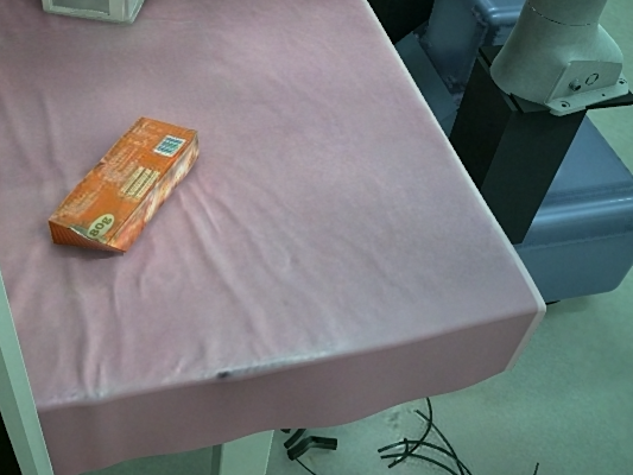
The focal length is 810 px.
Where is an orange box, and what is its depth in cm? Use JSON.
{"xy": [171, 152], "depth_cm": 107.3}
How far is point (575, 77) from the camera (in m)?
1.250
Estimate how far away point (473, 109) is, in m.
1.389
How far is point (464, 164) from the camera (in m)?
1.443
